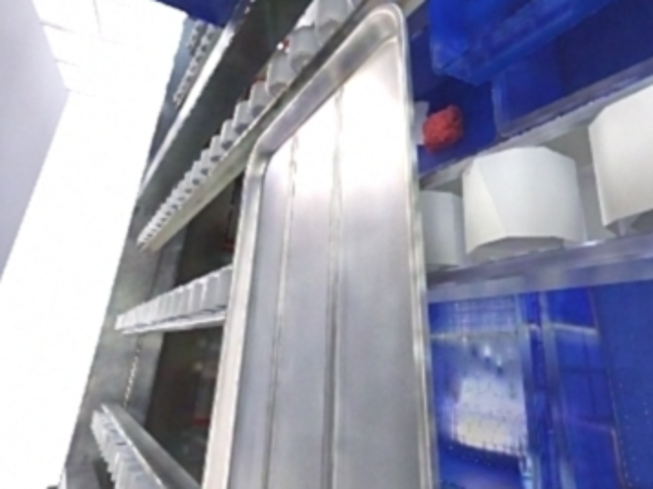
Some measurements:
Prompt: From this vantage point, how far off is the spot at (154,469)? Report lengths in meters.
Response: Roughly 0.390 meters from the viewpoint.

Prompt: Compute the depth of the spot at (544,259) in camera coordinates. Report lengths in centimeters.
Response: It's 9.5 centimeters away.

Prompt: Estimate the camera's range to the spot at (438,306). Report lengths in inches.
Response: 33.6 inches or so.

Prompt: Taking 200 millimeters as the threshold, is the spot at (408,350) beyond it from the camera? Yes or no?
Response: No.

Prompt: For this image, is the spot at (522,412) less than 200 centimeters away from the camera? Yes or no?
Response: Yes.

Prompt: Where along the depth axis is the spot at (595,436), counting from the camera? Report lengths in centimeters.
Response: 52.5 centimeters from the camera.

